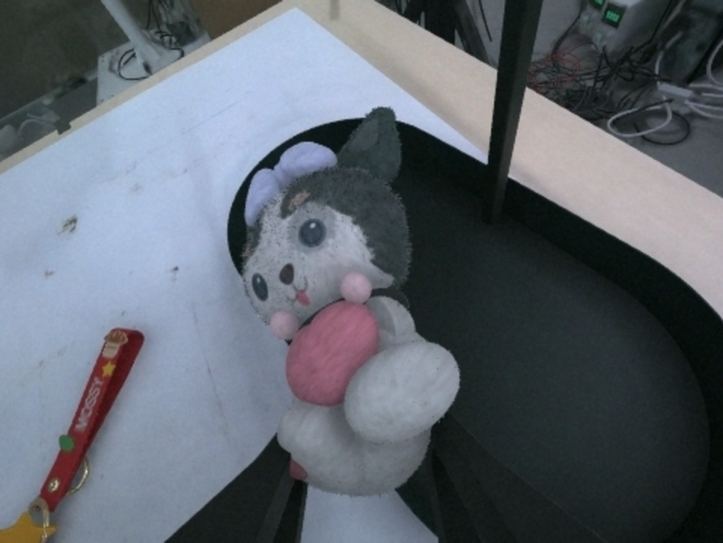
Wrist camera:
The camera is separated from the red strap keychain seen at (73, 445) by 19.5 cm.
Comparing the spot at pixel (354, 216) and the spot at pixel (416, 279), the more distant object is the spot at pixel (416, 279).
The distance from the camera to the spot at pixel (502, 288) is 19.4 cm.
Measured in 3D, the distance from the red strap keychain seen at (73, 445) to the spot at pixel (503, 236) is 29.3 cm.
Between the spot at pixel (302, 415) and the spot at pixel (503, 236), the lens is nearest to the spot at pixel (302, 415).
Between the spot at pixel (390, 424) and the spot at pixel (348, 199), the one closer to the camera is the spot at pixel (390, 424).
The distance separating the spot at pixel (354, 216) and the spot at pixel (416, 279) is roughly 11.9 cm.
